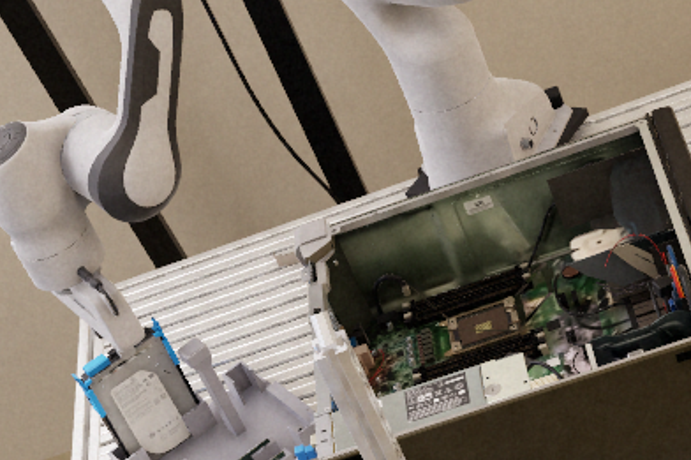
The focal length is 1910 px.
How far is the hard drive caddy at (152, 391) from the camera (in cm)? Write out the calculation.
Real span: about 11.1 cm
Endpoints: (104, 422), (183, 372)
Span in pixels = sqrt((183 - 104)^2 + (422 - 372)^2) = 93 px
Depth = focal length * real span / span in pixels = 1910 * 11.1 / 93 = 228.0 cm
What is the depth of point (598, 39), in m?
3.350
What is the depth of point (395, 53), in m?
2.340
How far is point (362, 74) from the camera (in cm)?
334.8
